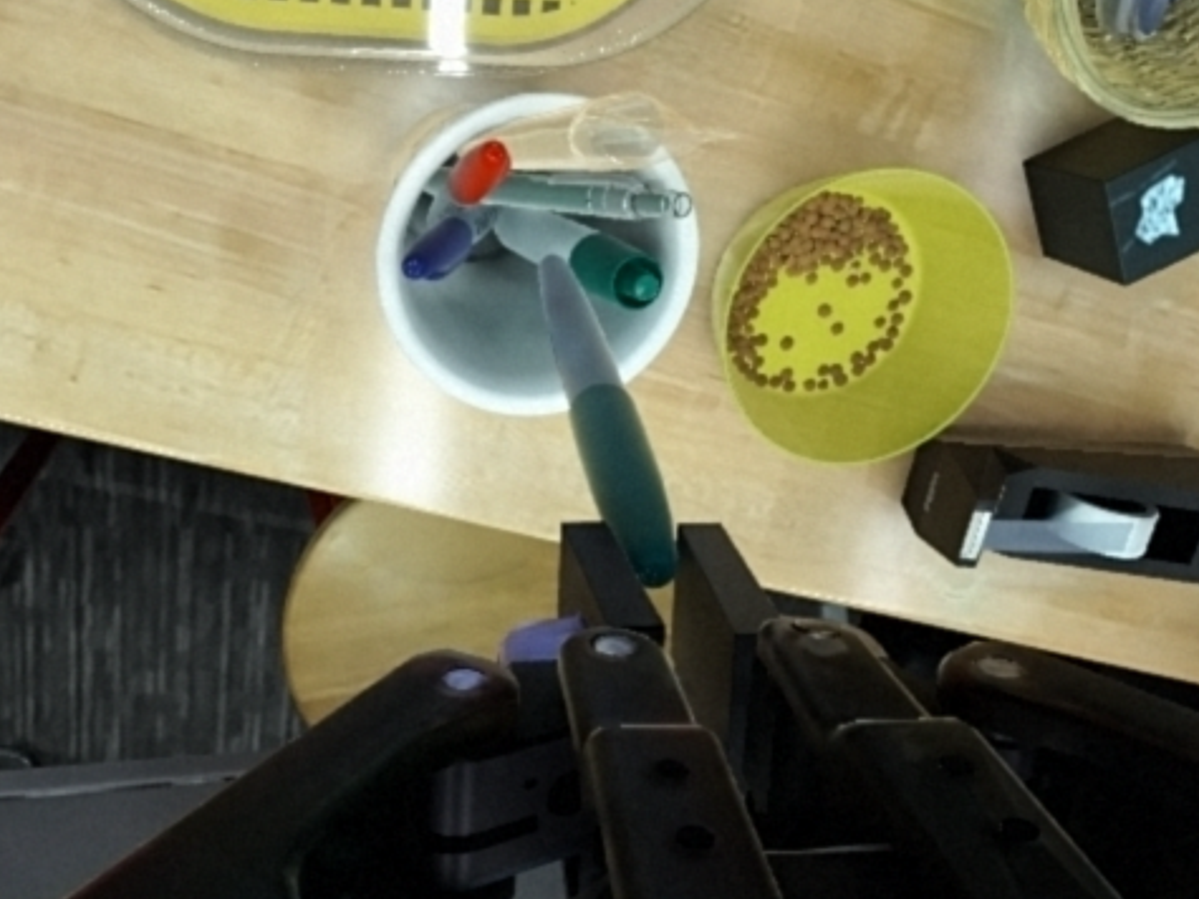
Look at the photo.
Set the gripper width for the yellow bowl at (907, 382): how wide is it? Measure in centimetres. About 12.3 centimetres.
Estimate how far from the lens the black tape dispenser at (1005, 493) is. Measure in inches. Roughly 18.6 inches.
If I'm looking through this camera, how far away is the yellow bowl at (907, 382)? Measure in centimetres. 46.9 centimetres from the camera.
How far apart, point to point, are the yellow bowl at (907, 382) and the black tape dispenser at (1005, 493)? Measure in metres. Close to 0.065 metres.
